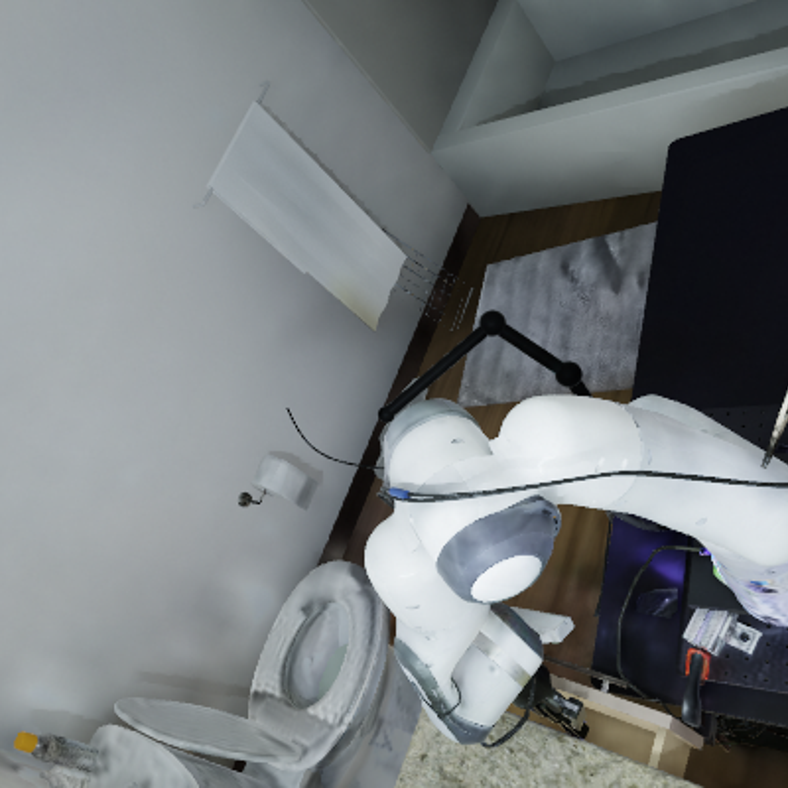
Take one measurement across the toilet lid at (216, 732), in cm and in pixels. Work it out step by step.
True size: about 44.7 cm
Opposite edges: (114, 707), (300, 754)
Size in pixels = sqrt((300 - 114)^2 + (754 - 707)^2) = 192 px
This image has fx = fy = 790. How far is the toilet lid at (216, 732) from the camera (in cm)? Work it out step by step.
Distance = focal length * true size / size in pixels = 790 * 44.7 / 192 = 183.9 cm
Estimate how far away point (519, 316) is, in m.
2.776
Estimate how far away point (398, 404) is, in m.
1.340
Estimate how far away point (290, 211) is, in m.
2.466
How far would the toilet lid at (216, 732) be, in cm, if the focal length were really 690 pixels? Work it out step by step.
Distance = focal length * true size / size in pixels = 690 * 44.7 / 192 = 160.6 cm
